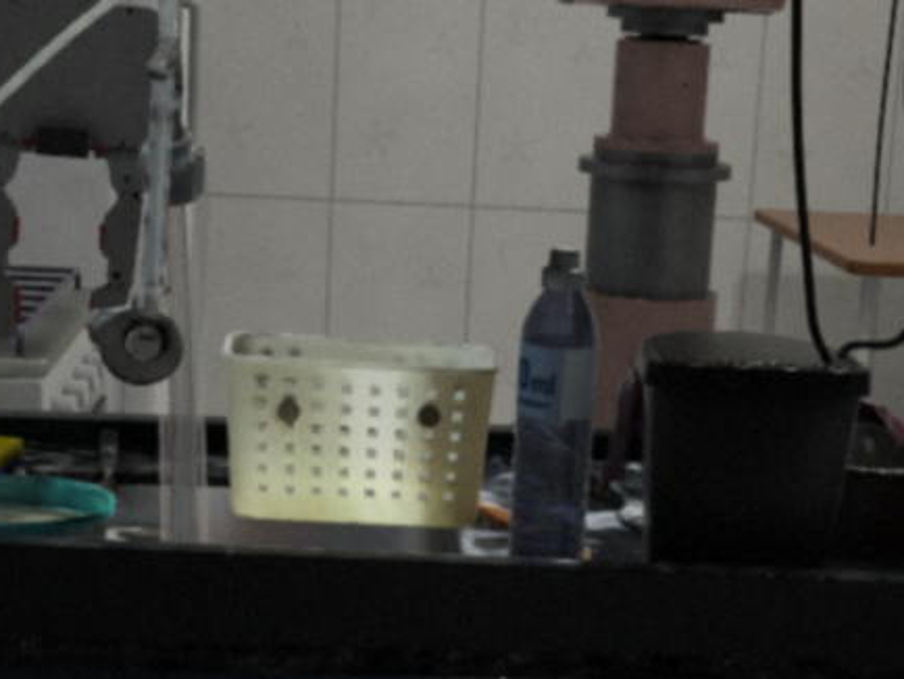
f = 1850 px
Operator: Would a 0.07 feet slot accommodate the tap at (151, 330) widthwise? (yes/no)
Robot: No
Operator: Tell me if the white basket at (434, 494) is wider than 0.8 feet. (yes/no)
Robot: No
Operator: How far away from the viewer does the tap at (151, 330) sit, in feet? No need to be exact.
Robot: 4 feet
Operator: Say the depth of the black bin. In feet, please. No need to be exact.
Robot: 4 feet
